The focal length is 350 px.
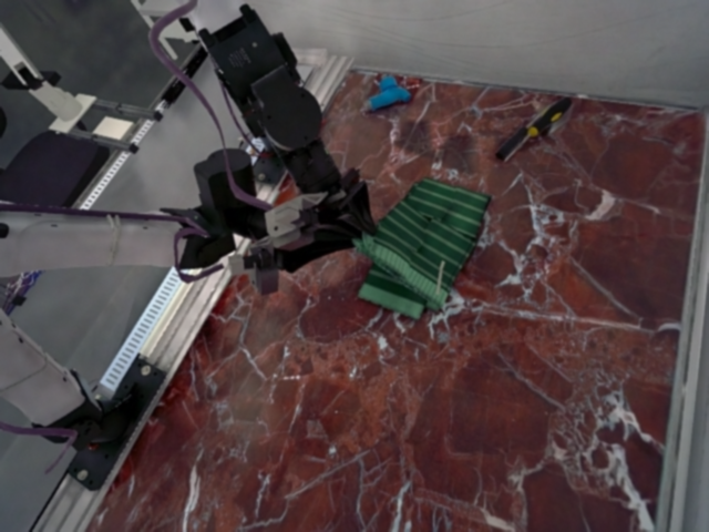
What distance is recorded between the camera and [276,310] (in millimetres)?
635

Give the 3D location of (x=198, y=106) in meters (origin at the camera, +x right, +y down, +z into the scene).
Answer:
(-0.405, -0.414, 0.922)

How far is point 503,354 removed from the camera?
0.523 m

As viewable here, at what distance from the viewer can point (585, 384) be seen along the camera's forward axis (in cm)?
48.5

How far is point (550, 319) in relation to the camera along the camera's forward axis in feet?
1.734

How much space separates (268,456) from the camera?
537 millimetres

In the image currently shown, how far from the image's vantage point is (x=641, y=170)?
0.593 meters

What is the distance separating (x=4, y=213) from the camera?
326 millimetres

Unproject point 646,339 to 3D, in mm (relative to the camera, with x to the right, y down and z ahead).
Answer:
(404, 102, 491)

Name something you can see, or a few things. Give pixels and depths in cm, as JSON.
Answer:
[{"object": "striped trousers", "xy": [442, 218], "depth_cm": 61.1}, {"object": "black screwdriver", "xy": [514, 141], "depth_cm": 65.0}]

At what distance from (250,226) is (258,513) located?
1.348ft

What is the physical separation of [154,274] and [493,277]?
0.653 meters

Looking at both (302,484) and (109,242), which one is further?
(302,484)

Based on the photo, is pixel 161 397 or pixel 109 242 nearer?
pixel 109 242

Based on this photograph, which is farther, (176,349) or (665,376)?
(176,349)

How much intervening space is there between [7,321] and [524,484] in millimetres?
632

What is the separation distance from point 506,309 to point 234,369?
0.458 meters

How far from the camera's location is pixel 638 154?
605mm
